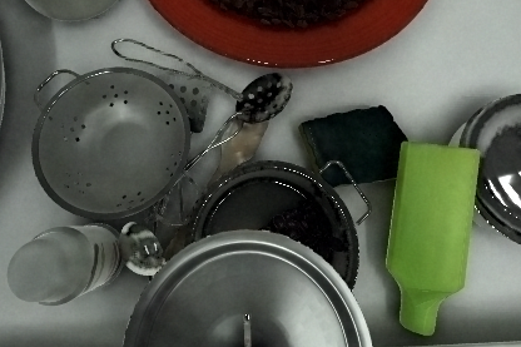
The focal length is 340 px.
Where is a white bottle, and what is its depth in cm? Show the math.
Position in the image: (80, 271)
Edges: (59, 226), (69, 301)
Size in pixels = √((69 - 59)² + (301 - 226)²) = 76 px
True size ≈ 3.9 cm
Depth = focal length · true size / size in pixels = 340 · 3.9 / 76 = 17.4 cm
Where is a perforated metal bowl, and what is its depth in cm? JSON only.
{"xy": [130, 149], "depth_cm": 23.9}
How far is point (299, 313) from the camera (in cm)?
13.7
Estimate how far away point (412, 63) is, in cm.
26.6
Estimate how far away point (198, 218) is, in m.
0.20
